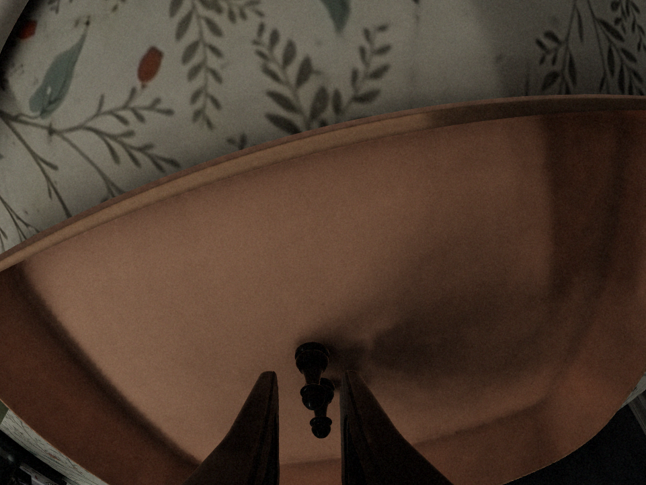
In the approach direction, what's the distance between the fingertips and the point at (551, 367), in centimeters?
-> 1.4 centimeters
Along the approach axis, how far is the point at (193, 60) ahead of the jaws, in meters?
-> 0.018 meters
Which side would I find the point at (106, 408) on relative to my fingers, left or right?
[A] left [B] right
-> A
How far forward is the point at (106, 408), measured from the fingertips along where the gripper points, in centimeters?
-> 1.0 centimeters
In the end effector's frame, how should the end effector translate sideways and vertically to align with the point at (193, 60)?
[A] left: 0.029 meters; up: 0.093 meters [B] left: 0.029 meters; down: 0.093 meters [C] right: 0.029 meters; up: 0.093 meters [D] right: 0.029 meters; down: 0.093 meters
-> A
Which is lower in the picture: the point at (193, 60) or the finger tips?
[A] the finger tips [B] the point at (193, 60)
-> A
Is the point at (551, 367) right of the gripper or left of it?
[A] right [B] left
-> A
